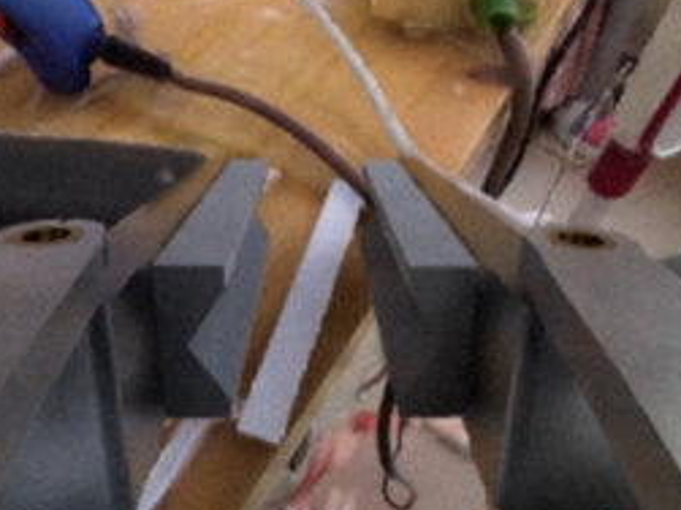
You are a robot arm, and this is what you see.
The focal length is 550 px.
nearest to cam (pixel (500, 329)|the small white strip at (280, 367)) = pixel (500, 329)
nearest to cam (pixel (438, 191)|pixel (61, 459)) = pixel (61, 459)
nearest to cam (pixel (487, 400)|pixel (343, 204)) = pixel (487, 400)
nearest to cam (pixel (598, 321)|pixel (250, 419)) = pixel (598, 321)
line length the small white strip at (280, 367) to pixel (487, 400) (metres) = 0.061
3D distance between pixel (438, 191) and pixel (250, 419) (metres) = 0.055
